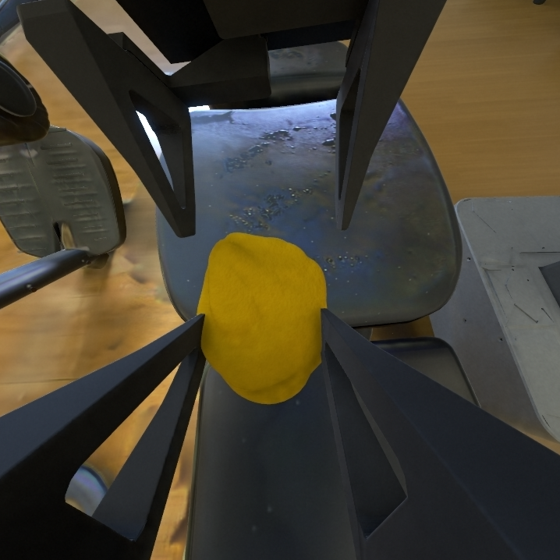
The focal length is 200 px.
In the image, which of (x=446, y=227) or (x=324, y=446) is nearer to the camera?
(x=324, y=446)

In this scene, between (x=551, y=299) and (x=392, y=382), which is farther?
(x=551, y=299)

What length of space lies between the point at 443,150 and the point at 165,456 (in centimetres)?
128.6

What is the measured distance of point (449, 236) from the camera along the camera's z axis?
21.5 centimetres

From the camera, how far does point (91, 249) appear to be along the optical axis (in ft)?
2.130

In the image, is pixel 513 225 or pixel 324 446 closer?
pixel 324 446

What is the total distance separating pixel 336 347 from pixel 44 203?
3.156ft

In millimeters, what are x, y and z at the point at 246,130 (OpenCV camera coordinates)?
(-53, -234, 299)

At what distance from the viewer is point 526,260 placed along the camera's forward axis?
1.366 feet

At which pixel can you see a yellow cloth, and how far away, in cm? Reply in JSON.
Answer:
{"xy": [266, 352], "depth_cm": 8.1}

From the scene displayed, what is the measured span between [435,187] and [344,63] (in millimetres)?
325

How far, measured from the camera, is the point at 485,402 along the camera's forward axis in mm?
410

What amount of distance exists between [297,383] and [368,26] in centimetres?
12.9

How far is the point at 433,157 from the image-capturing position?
25.5 centimetres

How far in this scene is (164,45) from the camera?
9.8 cm

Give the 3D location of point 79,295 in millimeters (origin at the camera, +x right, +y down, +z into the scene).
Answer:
(-715, 53, 702)

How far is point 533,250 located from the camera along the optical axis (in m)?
0.420

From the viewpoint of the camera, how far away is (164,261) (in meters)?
0.222
